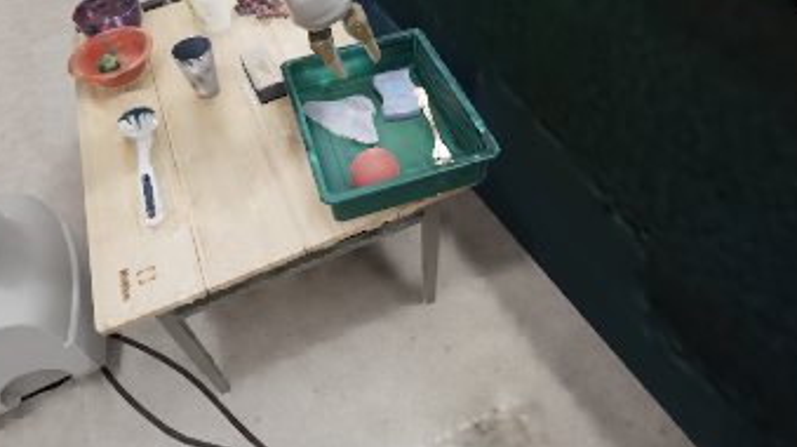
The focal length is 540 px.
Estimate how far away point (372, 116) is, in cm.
94.1
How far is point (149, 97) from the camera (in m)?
1.056
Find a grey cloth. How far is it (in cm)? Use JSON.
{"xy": [356, 114], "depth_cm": 92.1}
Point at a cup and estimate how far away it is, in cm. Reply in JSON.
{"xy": [186, 55], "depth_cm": 100.7}
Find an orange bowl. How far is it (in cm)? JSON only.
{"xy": [137, 43], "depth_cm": 112.0}
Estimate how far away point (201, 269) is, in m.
0.780
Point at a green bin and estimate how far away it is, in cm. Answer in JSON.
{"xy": [414, 48], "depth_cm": 98.3}
